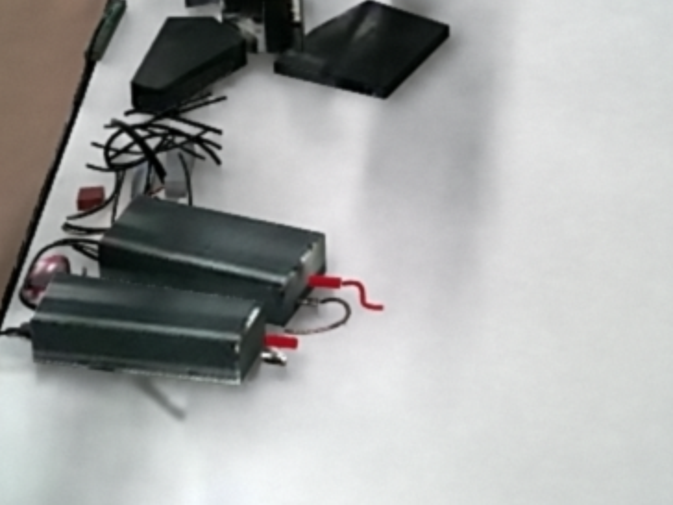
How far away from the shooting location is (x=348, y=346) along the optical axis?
3975 mm

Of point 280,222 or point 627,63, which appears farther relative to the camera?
point 627,63

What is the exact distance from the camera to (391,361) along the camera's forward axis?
12.950 ft

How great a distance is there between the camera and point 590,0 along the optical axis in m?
4.654

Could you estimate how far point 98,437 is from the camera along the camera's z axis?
3838 millimetres

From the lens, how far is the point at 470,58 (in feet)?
14.866

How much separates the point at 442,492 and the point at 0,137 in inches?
35.30

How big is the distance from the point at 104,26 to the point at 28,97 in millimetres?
175

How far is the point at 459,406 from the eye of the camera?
3.870m

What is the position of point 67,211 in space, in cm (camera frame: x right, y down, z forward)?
(-30.1, -4.6, 423.7)

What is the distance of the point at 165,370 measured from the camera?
3.922 metres

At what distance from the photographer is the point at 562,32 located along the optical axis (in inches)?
180.44

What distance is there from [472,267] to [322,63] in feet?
1.585

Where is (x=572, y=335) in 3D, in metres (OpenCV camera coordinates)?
(0.248, 0.088, 3.981)

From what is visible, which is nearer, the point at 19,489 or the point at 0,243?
the point at 19,489

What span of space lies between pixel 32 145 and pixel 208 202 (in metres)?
0.249

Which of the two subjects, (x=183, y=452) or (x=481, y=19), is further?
(x=481, y=19)
